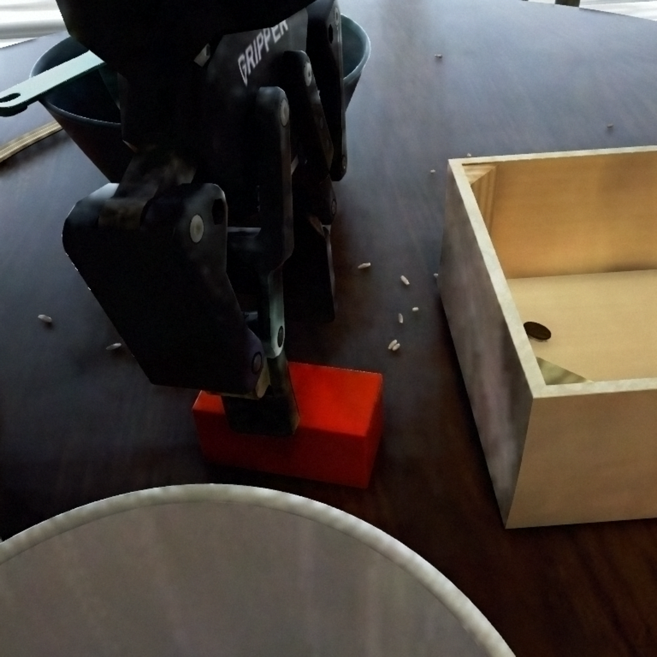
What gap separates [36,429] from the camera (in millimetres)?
286

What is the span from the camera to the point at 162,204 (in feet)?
0.480

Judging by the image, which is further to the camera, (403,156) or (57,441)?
(403,156)

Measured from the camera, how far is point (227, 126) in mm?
169

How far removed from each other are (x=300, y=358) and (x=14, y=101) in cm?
18.3

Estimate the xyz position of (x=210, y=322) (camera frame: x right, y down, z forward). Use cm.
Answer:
(-2.5, -0.1, 16.1)

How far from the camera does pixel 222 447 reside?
10.27 inches

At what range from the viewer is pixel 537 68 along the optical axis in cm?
52.3

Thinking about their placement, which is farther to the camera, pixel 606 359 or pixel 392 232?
pixel 392 232

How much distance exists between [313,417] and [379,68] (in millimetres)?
364

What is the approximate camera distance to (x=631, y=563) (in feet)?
0.760

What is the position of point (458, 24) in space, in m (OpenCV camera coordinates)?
(0.103, -0.241, 0.597)

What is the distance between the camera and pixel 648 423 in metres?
0.210

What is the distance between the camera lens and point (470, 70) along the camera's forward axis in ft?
1.725

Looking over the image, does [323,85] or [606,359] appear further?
[606,359]

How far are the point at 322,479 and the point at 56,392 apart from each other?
117mm

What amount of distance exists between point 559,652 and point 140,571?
0.145 metres
